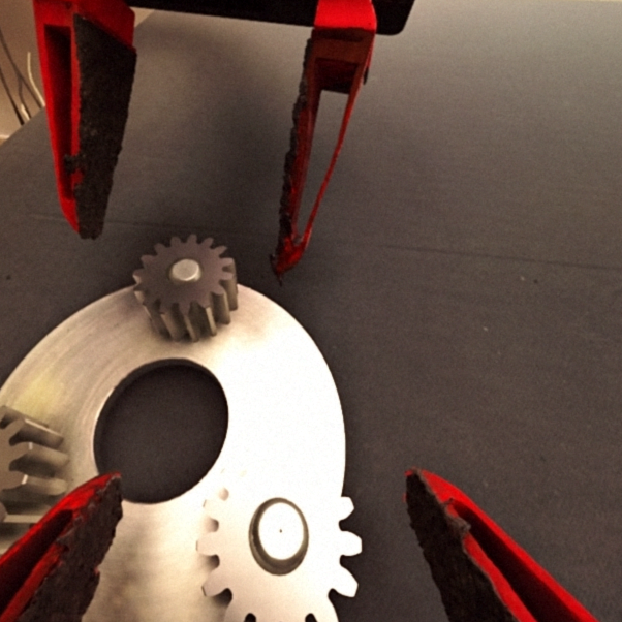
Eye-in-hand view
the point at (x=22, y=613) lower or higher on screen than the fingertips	Lower.
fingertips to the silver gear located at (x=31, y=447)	73 millimeters.
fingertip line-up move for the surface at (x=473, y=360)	Right by 94 millimeters, up by 2 millimeters.
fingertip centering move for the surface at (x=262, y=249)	Left by 2 millimeters, up by 47 millimeters.
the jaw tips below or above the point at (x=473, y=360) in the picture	Below.
